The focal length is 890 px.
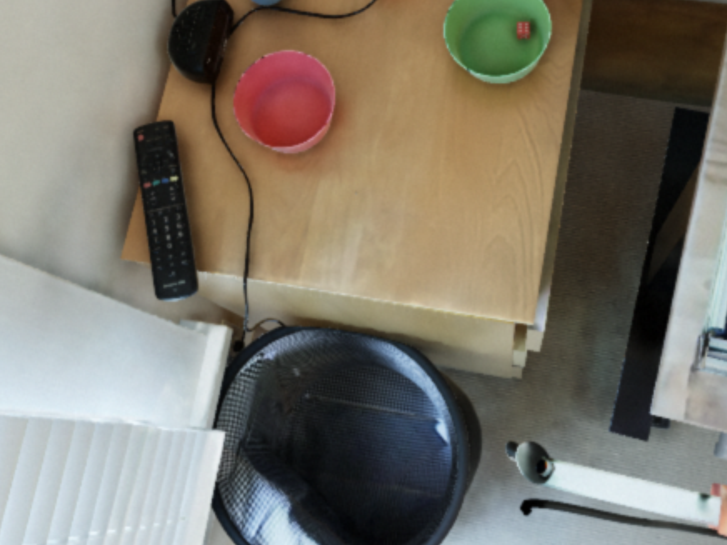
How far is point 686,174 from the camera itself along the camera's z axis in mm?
1584

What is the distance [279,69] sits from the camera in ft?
3.41

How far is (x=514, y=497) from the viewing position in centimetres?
165.4

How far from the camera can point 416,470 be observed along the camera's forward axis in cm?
168.4

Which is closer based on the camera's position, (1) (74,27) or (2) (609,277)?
(1) (74,27)

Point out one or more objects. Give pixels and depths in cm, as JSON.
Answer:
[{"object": "black remote", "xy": [180, 270], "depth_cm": 100.7}, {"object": "laundry hamper", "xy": [309, 449], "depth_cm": 172.4}, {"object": "pink bowl", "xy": [267, 94], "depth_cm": 105.8}, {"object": "green bowl", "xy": [491, 35], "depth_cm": 102.8}]

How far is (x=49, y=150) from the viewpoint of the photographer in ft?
2.95

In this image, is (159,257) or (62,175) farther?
(159,257)

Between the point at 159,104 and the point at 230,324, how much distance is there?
0.49m

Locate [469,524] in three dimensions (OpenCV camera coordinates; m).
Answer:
(0.196, 0.463, 1.658)

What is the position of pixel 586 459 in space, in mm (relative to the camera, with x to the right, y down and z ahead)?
(412, 344, 1647)

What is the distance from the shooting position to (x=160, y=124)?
3.435 ft

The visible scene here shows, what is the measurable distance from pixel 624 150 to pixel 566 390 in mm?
492

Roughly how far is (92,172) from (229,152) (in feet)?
0.50

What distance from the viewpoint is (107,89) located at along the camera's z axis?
994 mm

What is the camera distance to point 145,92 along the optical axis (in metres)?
1.09

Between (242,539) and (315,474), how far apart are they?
1.315 feet

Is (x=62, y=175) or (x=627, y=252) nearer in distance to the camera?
(x=62, y=175)
